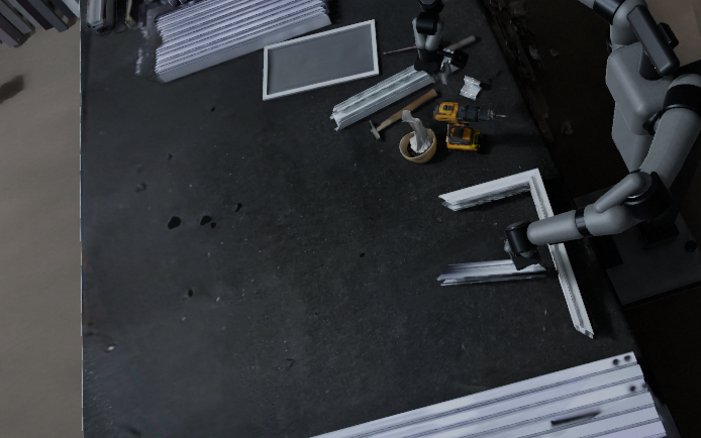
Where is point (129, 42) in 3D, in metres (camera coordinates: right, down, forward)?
(-0.925, -0.743, 2.629)

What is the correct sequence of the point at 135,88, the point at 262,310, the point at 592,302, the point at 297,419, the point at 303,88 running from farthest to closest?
the point at 135,88
the point at 303,88
the point at 262,310
the point at 297,419
the point at 592,302

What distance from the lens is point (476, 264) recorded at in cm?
171.2

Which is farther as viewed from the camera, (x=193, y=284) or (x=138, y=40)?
(x=138, y=40)

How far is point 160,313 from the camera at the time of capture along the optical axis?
206.4 cm

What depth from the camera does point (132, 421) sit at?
194.9 centimetres

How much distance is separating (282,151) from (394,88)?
0.448 meters

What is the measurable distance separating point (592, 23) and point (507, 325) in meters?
1.982

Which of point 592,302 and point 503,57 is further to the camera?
point 503,57

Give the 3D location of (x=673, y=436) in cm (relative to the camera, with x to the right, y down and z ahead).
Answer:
(78.7, 53.1, 147.3)

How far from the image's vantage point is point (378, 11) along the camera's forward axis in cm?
227.5

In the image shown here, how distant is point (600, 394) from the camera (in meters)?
1.490

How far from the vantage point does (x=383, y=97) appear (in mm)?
2071

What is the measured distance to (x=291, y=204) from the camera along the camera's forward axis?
81.34 inches

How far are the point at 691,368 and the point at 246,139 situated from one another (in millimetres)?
1885

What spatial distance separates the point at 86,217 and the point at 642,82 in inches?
75.49

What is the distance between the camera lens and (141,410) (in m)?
1.953
